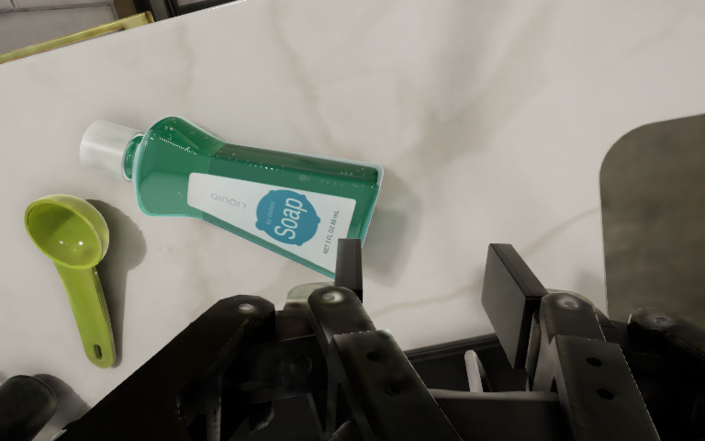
By how much should the gripper move forward to bring its tips level with the yellow-green strip at [29, 50]?
Answer: around 258 mm
Looking at the image, how far left or right of the fingertips is the spot at pixel [0, 401]?
Answer: left 216 mm
sideways and vertical correction to aim the gripper at the dish soap at [315, 201]?
Answer: left 36 mm; up 8 mm
remaining gripper advance to the spot at pixel [5, 301]?
Answer: around 120 mm
Figure out whether the green spoon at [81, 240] lies left or right of the hand.
Answer: left
